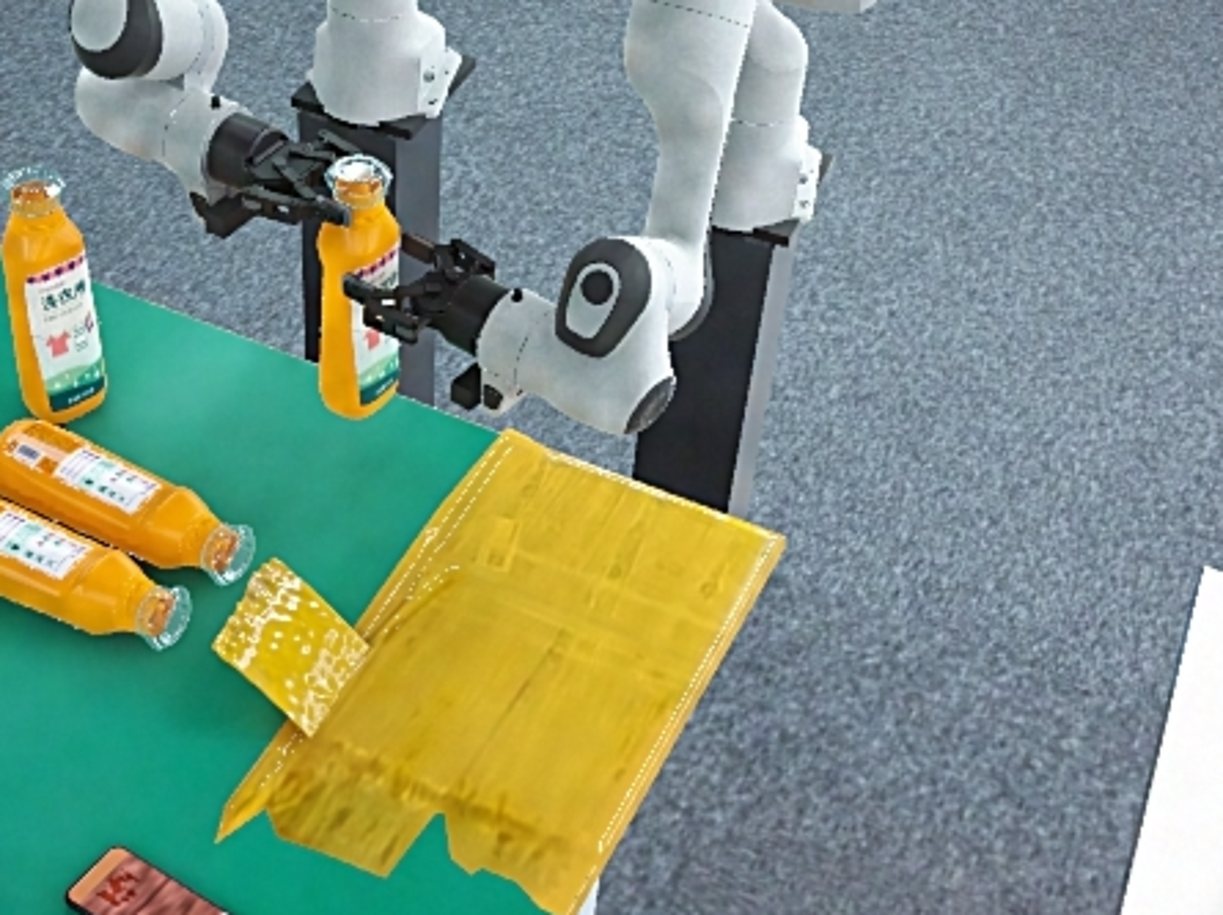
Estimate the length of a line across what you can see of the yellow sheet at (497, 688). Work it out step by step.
Actual size ≈ 33.7 cm
Opposite edges: (363, 612), (655, 777)
Size in pixels = √((655 - 363)² + (777 - 612)²) = 335 px
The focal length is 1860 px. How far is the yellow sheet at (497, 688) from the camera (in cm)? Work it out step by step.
Depth = focal length × actual size / size in pixels = 1860 × 33.7 / 335 = 187.1 cm
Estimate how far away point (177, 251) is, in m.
3.42
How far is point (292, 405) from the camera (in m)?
2.06
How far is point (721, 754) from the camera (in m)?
2.63
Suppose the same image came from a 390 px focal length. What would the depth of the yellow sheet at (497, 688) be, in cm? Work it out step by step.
Depth = focal length × actual size / size in pixels = 390 × 33.7 / 335 = 39.2 cm
